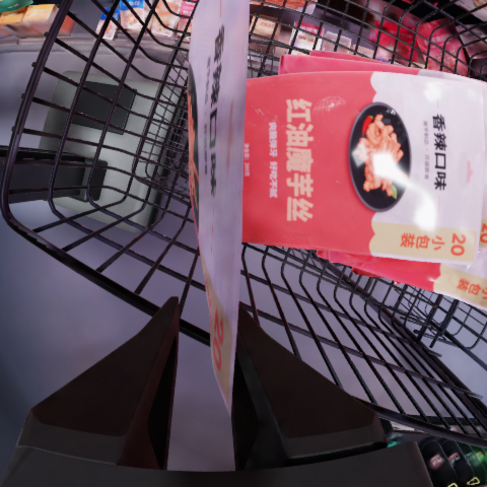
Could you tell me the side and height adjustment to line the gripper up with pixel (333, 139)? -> Right: 11.8 cm / up: 3.8 cm.
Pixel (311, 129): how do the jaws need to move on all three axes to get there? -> Right: 10.1 cm / up: 4.4 cm / forward: 19.0 cm.
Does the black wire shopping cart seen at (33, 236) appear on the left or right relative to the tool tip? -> Left.
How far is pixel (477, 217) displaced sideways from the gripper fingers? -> Right: 25.7 cm.
